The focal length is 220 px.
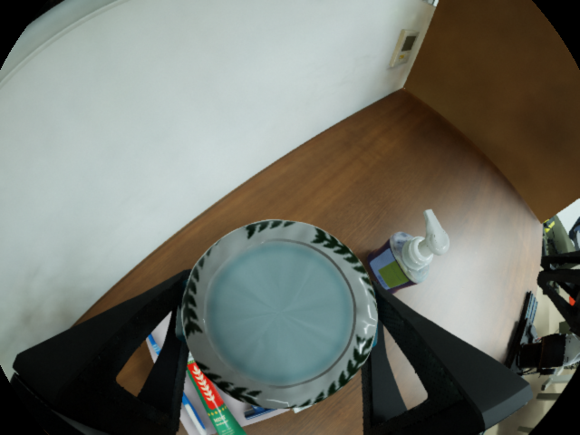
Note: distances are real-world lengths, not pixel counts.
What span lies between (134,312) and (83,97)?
0.205 meters

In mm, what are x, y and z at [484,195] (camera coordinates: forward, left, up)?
(486, -576, 66)

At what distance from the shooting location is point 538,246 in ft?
1.405

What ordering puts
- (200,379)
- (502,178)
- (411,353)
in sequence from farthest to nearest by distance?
(502,178), (200,379), (411,353)

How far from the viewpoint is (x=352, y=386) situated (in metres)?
0.280

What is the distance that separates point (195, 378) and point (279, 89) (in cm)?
40.1

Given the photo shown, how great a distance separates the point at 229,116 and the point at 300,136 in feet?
0.693

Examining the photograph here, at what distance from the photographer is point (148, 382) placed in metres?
0.058

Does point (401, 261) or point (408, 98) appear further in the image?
point (408, 98)

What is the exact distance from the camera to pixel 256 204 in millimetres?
414

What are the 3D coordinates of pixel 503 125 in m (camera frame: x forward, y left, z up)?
(0.459, -0.712, 0.307)

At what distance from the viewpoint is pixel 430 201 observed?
0.452 meters

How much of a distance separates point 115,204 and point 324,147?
0.429 metres

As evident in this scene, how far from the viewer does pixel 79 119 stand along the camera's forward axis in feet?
0.416

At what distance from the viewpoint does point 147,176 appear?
245 mm

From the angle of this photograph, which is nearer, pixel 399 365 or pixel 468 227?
pixel 399 365

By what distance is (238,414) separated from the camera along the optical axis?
183 millimetres
